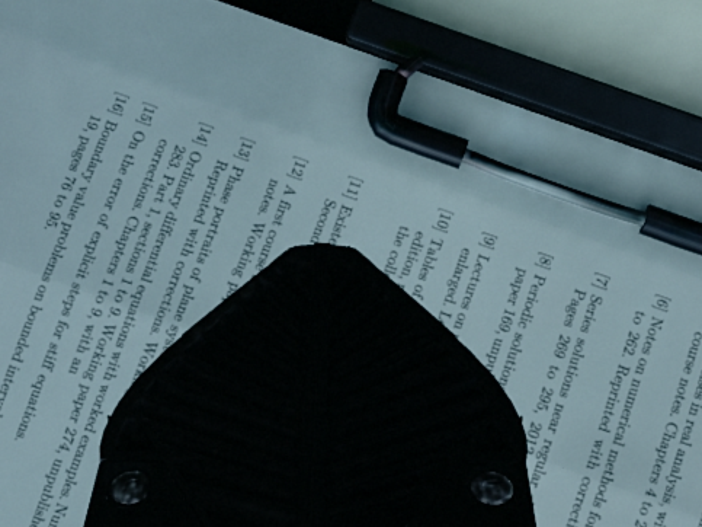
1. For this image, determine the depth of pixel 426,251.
~27.0 cm
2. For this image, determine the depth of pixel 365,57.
~27.8 cm
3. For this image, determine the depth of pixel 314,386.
~13.4 cm
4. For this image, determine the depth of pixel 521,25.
~28.5 cm
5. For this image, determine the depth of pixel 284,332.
~14.2 cm
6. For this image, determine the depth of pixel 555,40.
~28.4 cm
